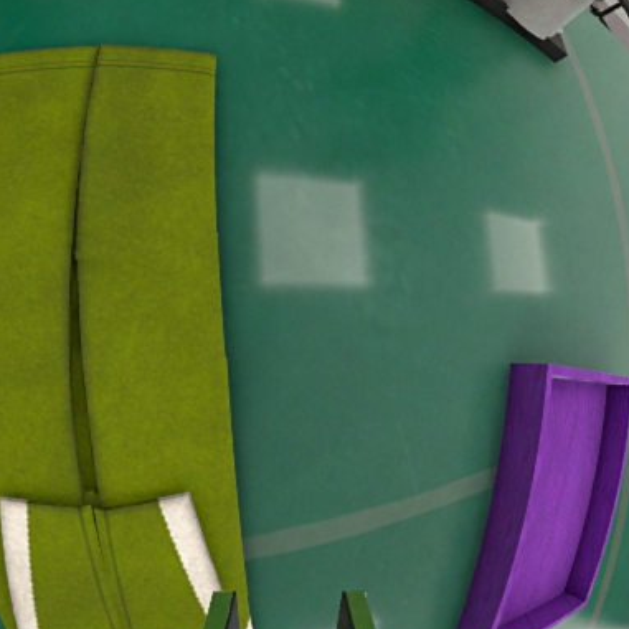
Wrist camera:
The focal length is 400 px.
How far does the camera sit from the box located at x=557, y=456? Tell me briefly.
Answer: About 12.7 in from the camera.
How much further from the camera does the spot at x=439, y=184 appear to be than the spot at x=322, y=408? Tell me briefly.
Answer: Roughly 2.1 in.
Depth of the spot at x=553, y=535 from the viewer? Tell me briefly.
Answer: Maybe 12.7 in.
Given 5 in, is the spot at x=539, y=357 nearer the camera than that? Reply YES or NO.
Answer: NO.
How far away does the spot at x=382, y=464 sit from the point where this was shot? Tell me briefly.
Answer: Approximately 9.7 in.
